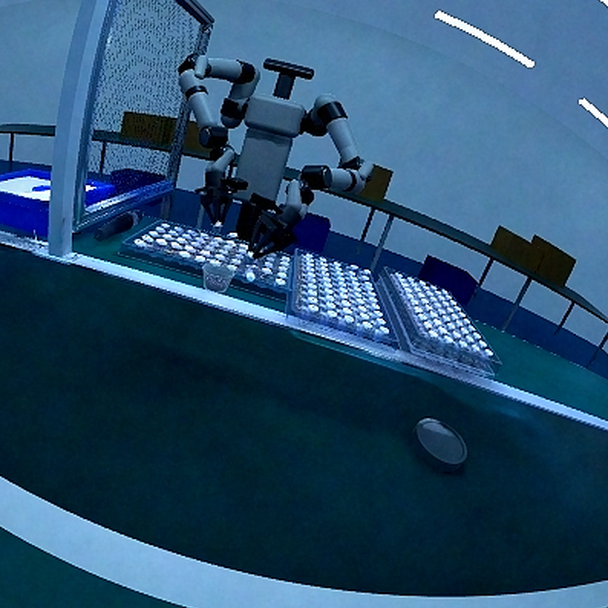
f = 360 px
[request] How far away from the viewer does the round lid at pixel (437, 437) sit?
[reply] about 55.2 cm
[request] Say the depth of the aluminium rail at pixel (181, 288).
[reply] about 73.9 cm
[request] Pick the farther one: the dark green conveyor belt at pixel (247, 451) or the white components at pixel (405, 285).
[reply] the white components
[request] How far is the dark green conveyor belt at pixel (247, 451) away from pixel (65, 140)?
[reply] about 68.3 cm
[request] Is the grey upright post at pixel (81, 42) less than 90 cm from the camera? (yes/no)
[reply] yes
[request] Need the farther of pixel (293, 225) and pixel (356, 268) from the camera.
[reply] pixel (356, 268)
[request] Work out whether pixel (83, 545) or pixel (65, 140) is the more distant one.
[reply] pixel (65, 140)
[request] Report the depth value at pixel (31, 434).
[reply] about 32.3 cm
